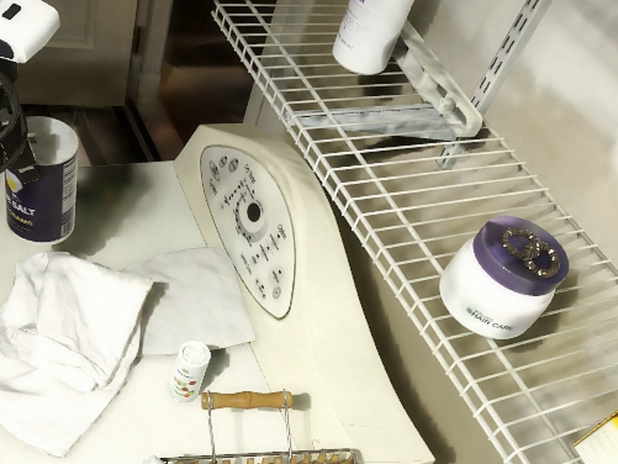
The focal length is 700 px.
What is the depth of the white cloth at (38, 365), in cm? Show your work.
Real size ≈ 23.9 cm
Edge pixels: (0, 422), (106, 268)
Apparent size = √((106 − 0)² + (422 − 268)²) = 187 px
Depth = focal length × real size / apparent size = 700 × 23.9 / 187 = 89.5 cm
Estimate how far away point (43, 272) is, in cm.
94.8
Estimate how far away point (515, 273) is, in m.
0.651
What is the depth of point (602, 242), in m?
0.891
